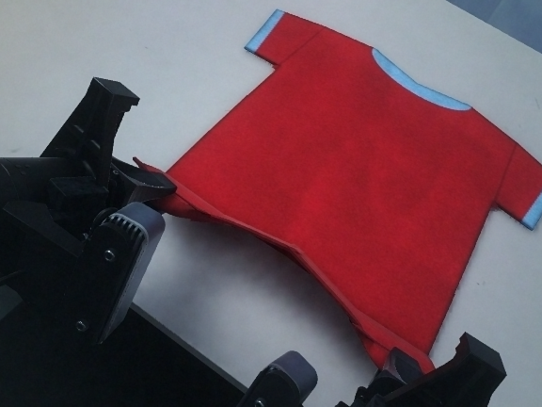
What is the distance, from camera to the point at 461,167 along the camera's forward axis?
508mm

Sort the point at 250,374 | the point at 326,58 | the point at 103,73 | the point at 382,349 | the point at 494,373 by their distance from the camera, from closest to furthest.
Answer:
1. the point at 494,373
2. the point at 382,349
3. the point at 250,374
4. the point at 103,73
5. the point at 326,58

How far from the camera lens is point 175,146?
447 millimetres

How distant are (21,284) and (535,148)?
23.90 inches

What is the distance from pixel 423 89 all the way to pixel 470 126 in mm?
81

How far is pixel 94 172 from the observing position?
0.829 ft

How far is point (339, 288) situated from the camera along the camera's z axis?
1.280 ft

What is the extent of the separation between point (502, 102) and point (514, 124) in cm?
4.3

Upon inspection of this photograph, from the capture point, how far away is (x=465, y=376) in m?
0.207

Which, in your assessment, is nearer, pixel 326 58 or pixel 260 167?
pixel 260 167

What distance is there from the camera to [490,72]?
0.635 meters

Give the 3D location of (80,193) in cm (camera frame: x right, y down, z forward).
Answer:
(-10.4, -0.5, 23.2)

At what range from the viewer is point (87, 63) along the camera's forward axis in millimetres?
483

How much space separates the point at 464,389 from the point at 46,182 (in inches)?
9.52

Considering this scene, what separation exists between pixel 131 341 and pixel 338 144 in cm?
57.5

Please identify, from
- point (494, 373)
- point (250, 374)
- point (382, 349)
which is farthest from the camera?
point (250, 374)

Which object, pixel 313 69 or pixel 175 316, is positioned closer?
pixel 175 316

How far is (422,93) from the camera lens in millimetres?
566

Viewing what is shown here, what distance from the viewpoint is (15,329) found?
30.77 inches

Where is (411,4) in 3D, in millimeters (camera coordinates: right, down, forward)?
(232, -329, 690)

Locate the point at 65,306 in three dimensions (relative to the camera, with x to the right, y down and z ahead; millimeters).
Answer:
(-102, 51, 212)

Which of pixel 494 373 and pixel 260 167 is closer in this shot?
pixel 494 373

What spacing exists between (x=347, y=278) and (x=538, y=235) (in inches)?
10.04
